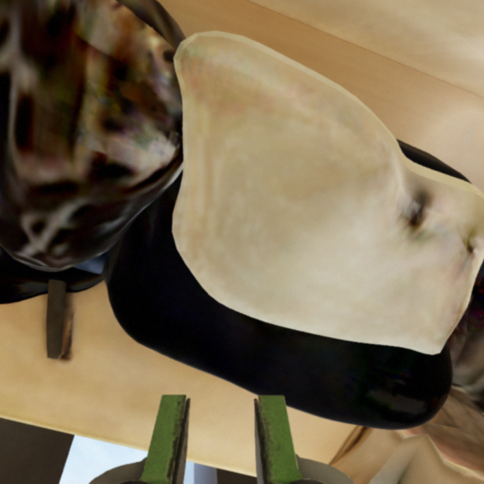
Side offset from my fingertips to the spot at 258,255? I need it in millimeters.
Answer:
23 millimeters to the right.
From the gripper's perspective, how far above or below its aim is the spot at 258,255? I need it in millimeters.
Answer:
17 millimeters up.
Does the spot at 467,337 lie on the left-hand or right-hand side of the gripper?
Answer:
Right.
how far is the spot at 27,121 off the gripper centerline, left or right? I need it in millimeters.
Answer:
121 millimeters to the left.
How far should I advance the hand so its fingertips are level with the spot at 467,337? I need it in millimeters.
Answer:
Approx. 288 millimeters.
